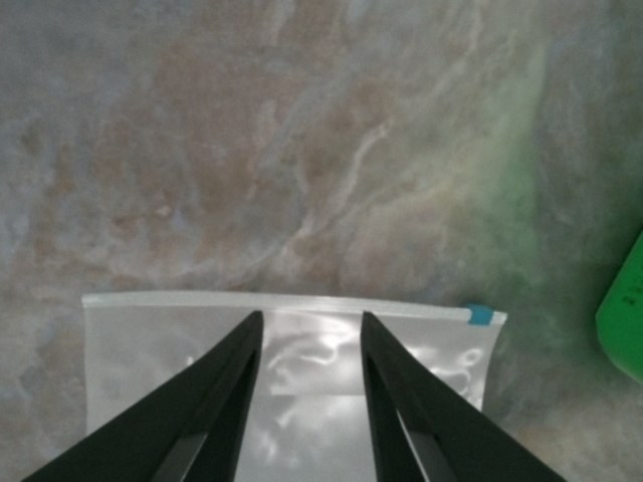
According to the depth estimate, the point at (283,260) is 15 cm from the camera.
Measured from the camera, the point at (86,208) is 14 cm away.
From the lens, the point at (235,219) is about 15 cm away.
